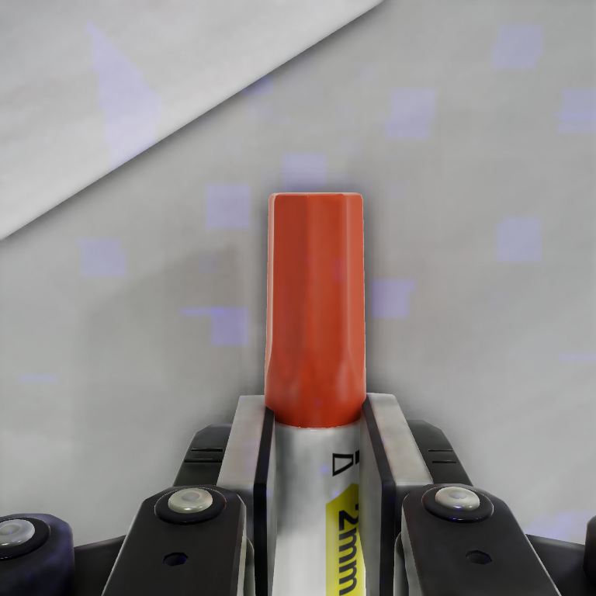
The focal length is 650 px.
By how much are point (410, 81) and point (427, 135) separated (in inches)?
0.40

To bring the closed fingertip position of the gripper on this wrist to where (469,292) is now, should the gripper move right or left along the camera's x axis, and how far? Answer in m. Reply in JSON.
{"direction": "right", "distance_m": 0.030}

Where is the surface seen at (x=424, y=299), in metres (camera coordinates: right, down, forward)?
(0.024, 0.000, 0.125)

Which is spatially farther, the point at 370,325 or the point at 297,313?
the point at 370,325

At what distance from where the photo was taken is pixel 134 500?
0.434 feet

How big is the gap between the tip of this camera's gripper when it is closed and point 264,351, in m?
0.021

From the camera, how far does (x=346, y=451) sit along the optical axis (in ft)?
0.344

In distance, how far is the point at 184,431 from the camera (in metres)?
0.130

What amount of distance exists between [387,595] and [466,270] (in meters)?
0.064

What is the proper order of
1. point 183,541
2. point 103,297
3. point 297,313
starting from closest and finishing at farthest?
point 183,541
point 297,313
point 103,297

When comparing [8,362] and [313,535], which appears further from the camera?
[8,362]

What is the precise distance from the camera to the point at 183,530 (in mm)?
66

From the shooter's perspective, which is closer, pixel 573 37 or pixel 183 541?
pixel 183 541

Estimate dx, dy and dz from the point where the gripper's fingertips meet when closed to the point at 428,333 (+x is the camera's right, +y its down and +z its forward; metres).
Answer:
(0.023, -0.020, 0.009)

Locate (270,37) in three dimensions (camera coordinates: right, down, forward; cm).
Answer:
(-0.4, -3.7, 9.1)

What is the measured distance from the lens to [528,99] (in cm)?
11.8

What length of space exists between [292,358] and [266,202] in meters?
0.034

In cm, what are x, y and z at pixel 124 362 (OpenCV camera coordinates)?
(-3.4, 1.3, 12.7)

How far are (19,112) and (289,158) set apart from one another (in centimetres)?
6.5

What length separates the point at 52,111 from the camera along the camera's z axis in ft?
0.215

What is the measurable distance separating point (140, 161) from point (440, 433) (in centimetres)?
7.2

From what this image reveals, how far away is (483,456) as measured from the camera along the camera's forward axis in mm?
131

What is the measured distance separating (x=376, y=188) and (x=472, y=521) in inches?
2.71

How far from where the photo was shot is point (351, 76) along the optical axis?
0.117 metres

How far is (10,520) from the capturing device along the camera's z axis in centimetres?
6.7

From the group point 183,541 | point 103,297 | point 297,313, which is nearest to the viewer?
point 183,541
